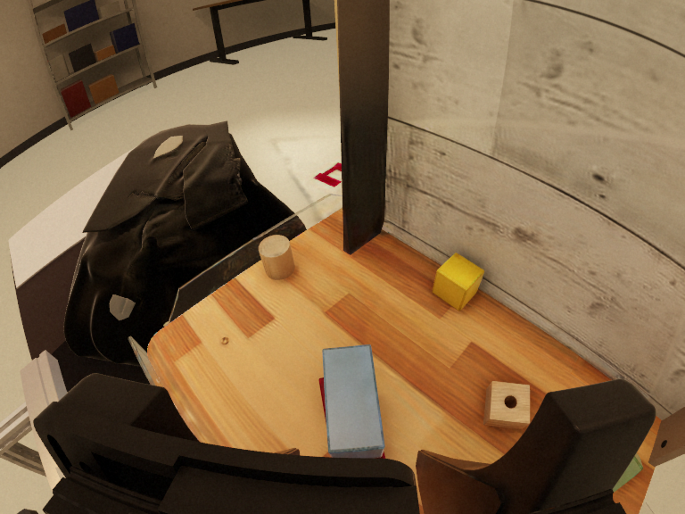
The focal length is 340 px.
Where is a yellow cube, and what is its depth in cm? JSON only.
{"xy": [464, 278], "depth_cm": 24.9}
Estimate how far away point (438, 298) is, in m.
0.274
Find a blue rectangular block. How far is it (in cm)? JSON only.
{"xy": [353, 405], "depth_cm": 16.0}
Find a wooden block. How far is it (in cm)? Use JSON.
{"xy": [520, 399], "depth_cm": 19.4}
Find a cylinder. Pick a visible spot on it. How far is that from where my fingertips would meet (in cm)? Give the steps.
Where the fingertips would meet: at (358, 457), depth ≈ 13.8 cm
Cylinder: at (280, 259), depth ≈ 28.0 cm
Forward = object depth − fingertip depth = 28.0 − 13.8 = 14.2 cm
Right of the fingertips ≈ -5.9 cm
Down from the fingertips ≈ -9.1 cm
Straight-line distance = √(forward² + right² + down²) = √(14.2² + (-5.9)² + (-9.1)²) = 17.9 cm
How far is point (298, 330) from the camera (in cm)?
26.0
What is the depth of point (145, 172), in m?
0.459
